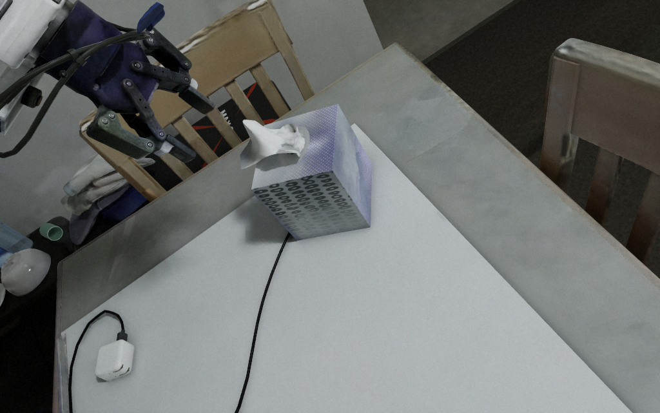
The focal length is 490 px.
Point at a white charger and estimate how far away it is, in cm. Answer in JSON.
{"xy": [113, 357], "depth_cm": 68.1}
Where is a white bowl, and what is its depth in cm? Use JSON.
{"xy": [15, 281], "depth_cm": 147.2}
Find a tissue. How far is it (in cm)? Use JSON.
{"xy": [266, 137], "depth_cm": 59.6}
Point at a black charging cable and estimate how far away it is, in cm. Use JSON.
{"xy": [241, 395], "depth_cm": 59.6}
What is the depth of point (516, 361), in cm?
49.2
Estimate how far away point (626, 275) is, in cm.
49.9
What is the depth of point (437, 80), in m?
0.778
